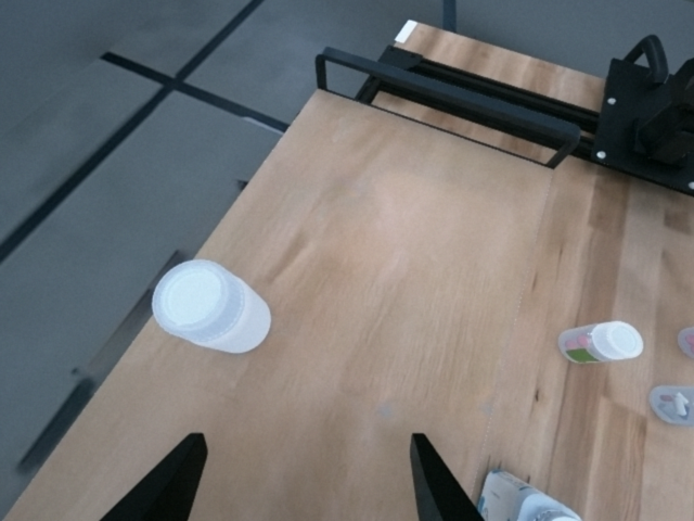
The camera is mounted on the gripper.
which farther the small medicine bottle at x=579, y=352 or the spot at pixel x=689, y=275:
spot at pixel x=689, y=275
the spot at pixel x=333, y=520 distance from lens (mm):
135
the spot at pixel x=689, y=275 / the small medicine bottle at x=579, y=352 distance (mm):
198
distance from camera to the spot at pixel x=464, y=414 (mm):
152
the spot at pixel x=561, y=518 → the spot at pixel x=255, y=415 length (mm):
209
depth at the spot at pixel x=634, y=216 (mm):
368
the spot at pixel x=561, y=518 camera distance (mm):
188
